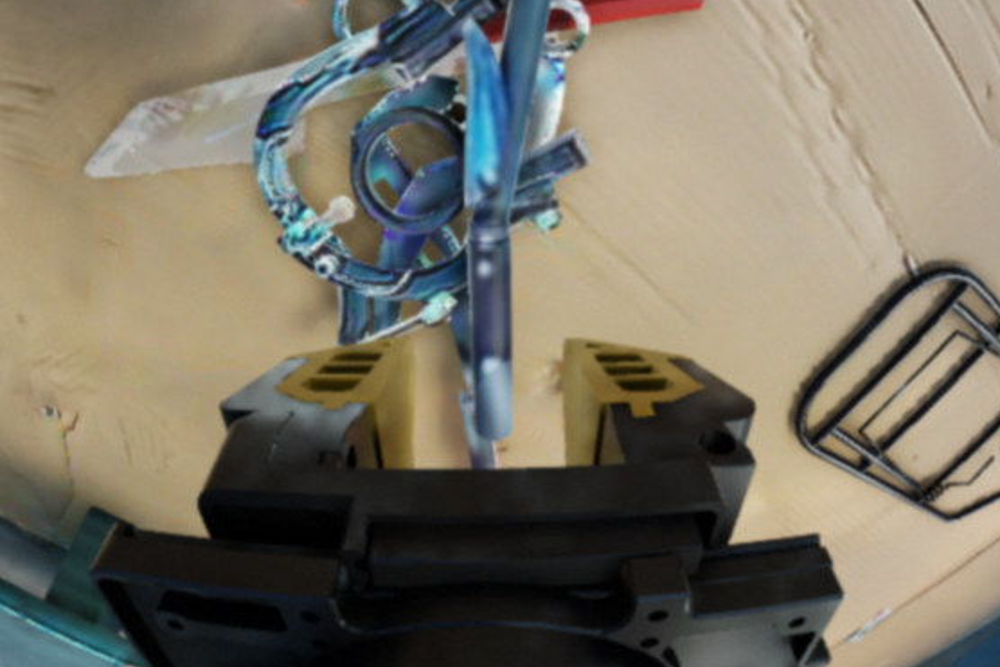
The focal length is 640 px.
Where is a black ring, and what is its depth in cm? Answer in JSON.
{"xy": [378, 207], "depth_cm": 23.3}
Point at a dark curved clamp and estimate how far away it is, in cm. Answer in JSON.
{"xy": [398, 38], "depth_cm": 20.6}
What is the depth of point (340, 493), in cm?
7.7
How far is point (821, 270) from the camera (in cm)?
28.0
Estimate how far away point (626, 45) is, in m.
0.230
